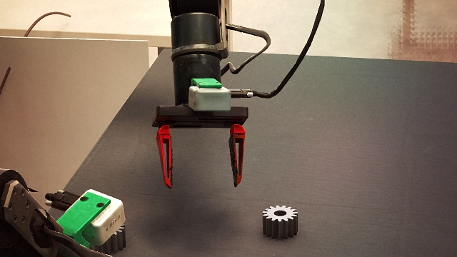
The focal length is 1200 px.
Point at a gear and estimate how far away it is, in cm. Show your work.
Pixel: (278, 218)
Edge pixels: (262, 222), (297, 222)
Size in pixels = 297 - 262 = 35 px
Real size ~ 4.2 cm
Depth = focal length * real size / size in pixels = 1200 * 4.2 / 35 = 144.0 cm
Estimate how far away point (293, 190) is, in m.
1.56
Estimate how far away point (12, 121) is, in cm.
247.2
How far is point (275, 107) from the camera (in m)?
1.82
